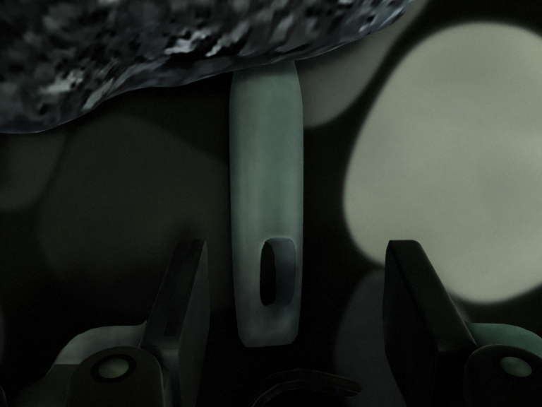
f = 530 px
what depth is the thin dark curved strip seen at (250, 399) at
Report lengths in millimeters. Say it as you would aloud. One hundred forty-nine millimetres.
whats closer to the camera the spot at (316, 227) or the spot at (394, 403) The spot at (394, 403).
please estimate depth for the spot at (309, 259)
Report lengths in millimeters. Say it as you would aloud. One hundred sixty-nine millimetres.
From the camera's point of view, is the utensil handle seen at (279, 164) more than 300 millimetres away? No.
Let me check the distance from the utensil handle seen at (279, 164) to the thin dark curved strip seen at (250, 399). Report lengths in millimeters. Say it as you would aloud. Sixty-nine millimetres.
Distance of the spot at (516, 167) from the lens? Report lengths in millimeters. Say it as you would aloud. One hundred fifty-five millimetres.
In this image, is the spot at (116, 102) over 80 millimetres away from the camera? Yes.
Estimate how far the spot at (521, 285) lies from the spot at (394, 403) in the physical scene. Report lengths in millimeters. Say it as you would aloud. Fifty millimetres.
